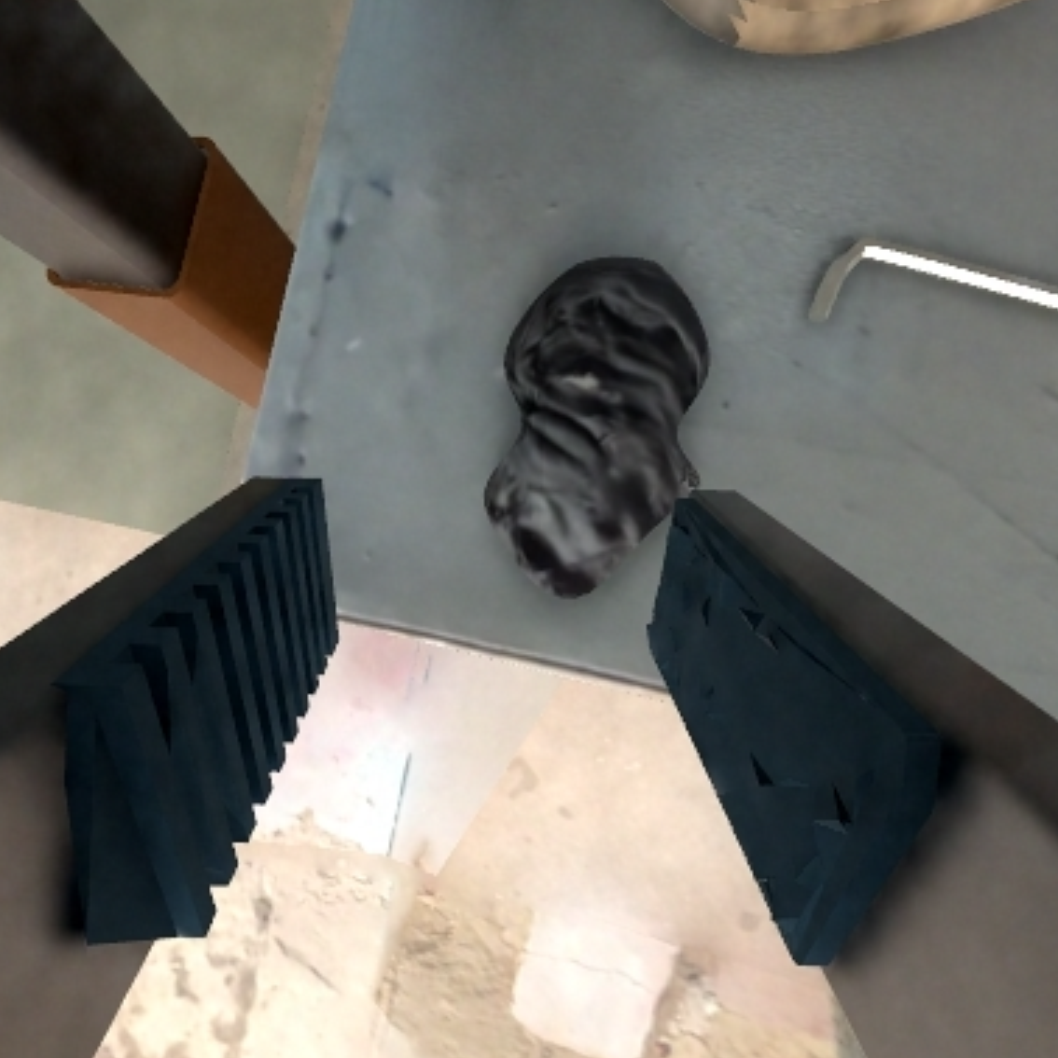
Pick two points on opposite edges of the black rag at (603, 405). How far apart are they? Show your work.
Real size ≈ 13.1 cm
Edges: (575, 598), (625, 257)
Size in the image = √((625 - 575)² + (598 - 257)²) = 345 px
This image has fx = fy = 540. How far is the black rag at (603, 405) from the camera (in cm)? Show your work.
Depth = focal length × real size / size in the image = 540 × 13.1 / 345 = 20.5 cm
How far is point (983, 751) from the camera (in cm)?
2.8
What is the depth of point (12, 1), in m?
0.30
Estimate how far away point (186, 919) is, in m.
0.04
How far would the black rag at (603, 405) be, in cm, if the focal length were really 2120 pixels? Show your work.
Depth = focal length × real size / size in the image = 2120 × 13.1 / 345 = 80.5 cm
